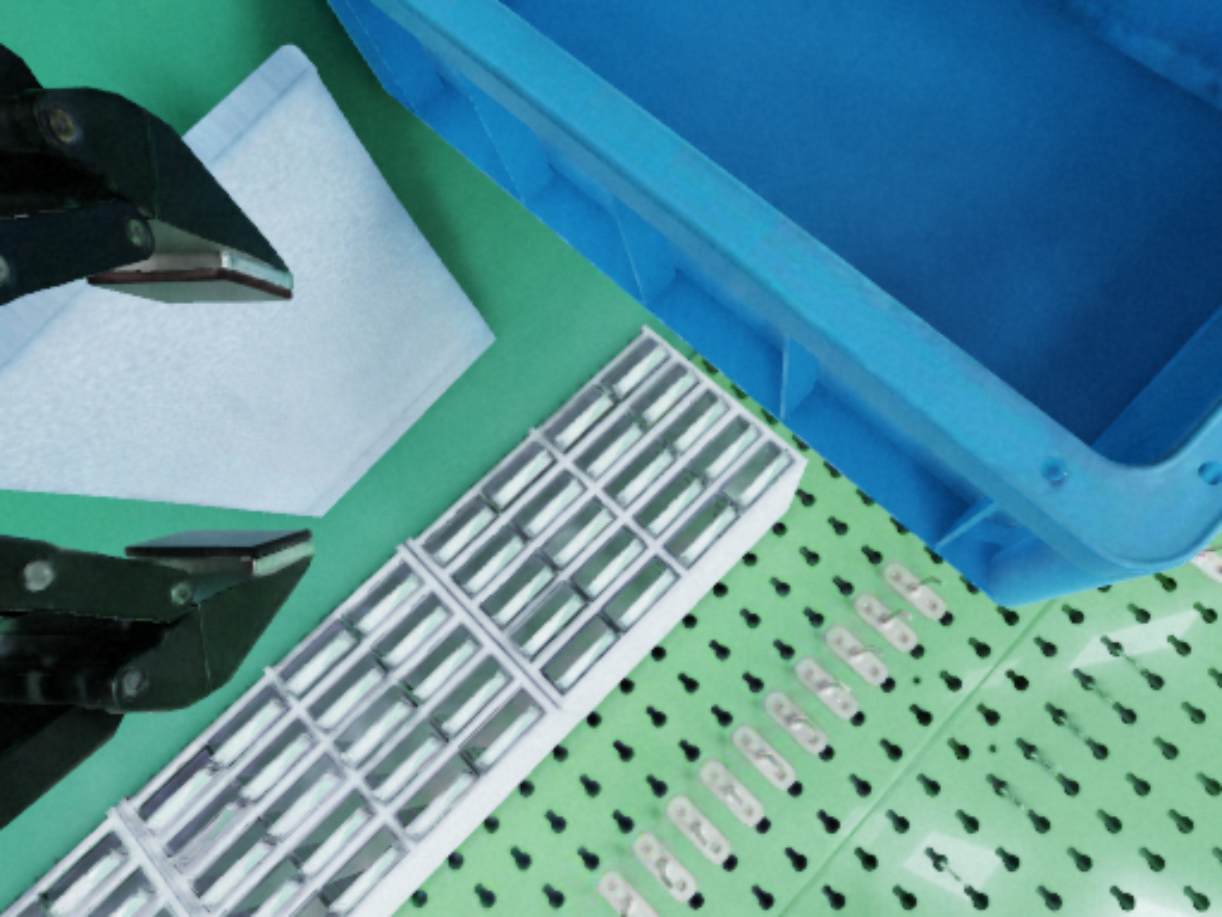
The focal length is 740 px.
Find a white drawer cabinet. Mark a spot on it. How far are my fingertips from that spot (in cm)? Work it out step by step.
Where the fingertips would meet: at (243, 418), depth ~ 15.5 cm
White drawer cabinet: at (332, 827), depth ~ 63.7 cm
Ahead = object depth - fingertip depth = 63.7 - 15.5 = 48.2 cm
Right of the fingertips ~ -18.9 cm
Down from the fingertips ~ 28.5 cm
Distance = sqrt(ahead**2 + right**2 + down**2) = sqrt(48.2**2 + (-18.9)**2 + 28.5**2) = 59.1 cm
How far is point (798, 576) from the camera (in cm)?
83.9
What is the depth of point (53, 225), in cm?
9.1
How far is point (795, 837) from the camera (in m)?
0.758
